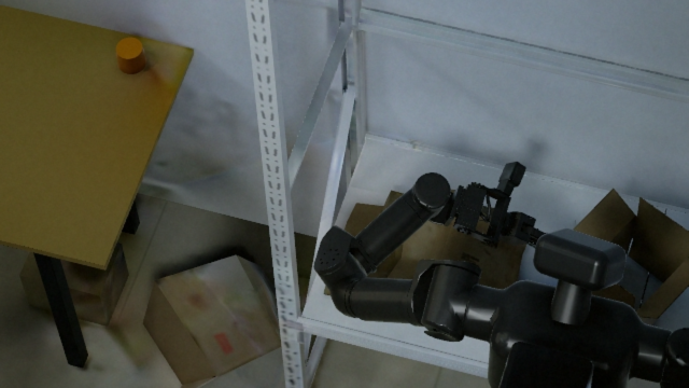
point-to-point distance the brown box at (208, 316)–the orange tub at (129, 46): 0.66 metres
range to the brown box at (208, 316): 4.86 metres
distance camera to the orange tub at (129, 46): 4.66 metres
